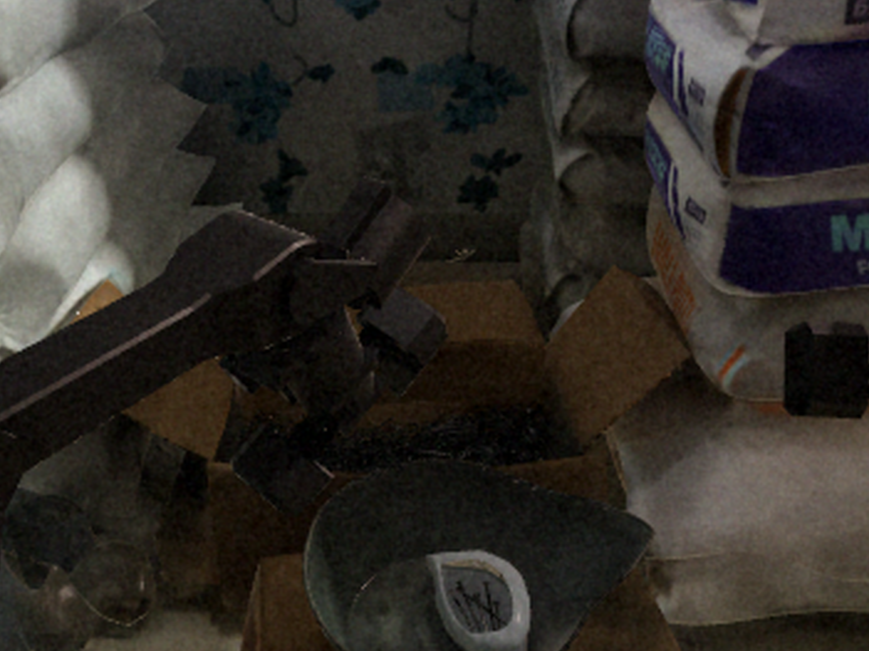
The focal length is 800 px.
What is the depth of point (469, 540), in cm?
80.4
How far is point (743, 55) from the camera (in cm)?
65.1
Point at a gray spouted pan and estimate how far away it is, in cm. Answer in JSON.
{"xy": [382, 543], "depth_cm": 80.3}
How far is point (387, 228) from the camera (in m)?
0.498
